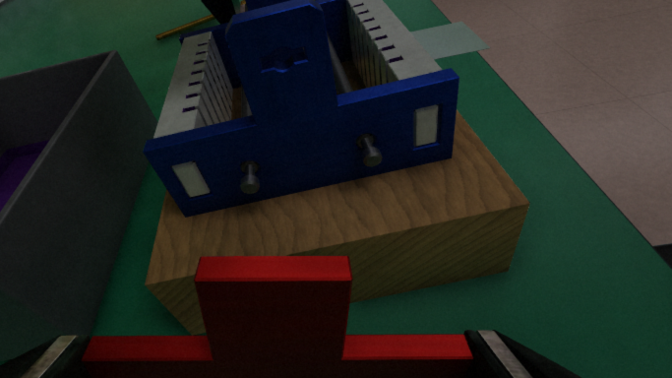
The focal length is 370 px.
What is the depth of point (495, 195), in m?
0.116
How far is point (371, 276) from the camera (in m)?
0.129
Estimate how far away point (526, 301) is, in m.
0.129
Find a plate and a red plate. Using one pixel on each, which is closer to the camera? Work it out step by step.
Plate: at (291, 157), depth ≈ 12.3 cm
Red plate: at (275, 327), depth ≈ 5.1 cm
Depths: 5.1 < 12.3
Closer: red plate
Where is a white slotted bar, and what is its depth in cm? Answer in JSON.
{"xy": [201, 75], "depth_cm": 14.6}
